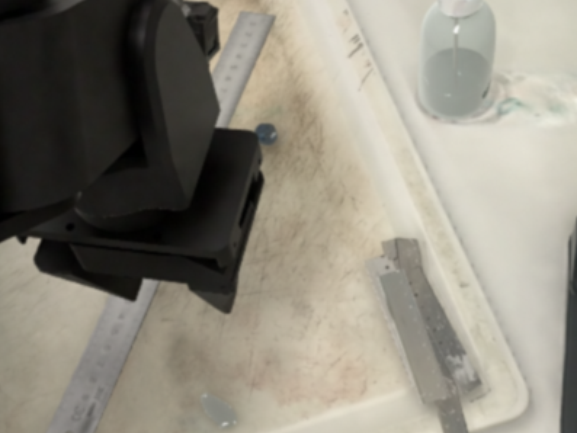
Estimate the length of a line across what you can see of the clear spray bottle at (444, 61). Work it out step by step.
Real span ~ 4.3 cm
Endpoints: (418, 61), (494, 61)
Span in pixels = 494 - 418 = 76 px
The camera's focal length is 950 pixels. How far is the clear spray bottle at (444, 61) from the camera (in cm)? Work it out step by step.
Depth = focal length * real span / span in pixels = 950 * 4.3 / 76 = 53.8 cm
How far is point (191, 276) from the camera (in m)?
0.41
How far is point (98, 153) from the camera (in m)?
0.31
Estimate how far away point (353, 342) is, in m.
0.50
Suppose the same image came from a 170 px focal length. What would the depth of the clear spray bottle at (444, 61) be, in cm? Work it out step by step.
Depth = focal length * real span / span in pixels = 170 * 4.3 / 76 = 9.6 cm
